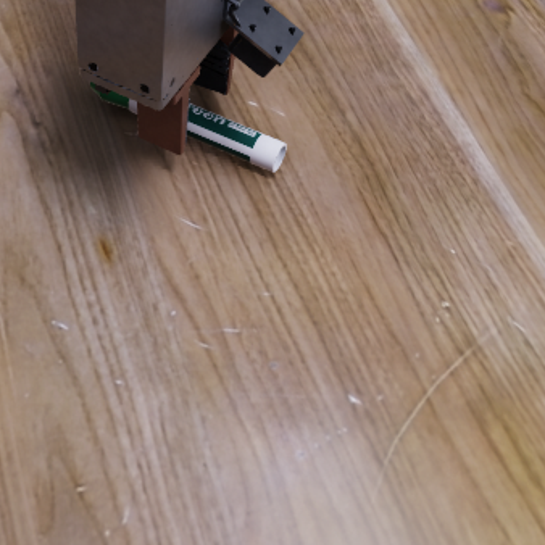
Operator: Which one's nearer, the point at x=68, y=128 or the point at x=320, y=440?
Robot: The point at x=320, y=440
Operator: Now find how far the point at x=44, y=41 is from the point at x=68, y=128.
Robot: 0.08 m
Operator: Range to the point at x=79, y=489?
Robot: 0.40 m
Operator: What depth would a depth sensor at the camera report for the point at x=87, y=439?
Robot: 0.41 m
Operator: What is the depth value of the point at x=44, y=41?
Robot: 0.55 m
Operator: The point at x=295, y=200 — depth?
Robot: 0.50 m
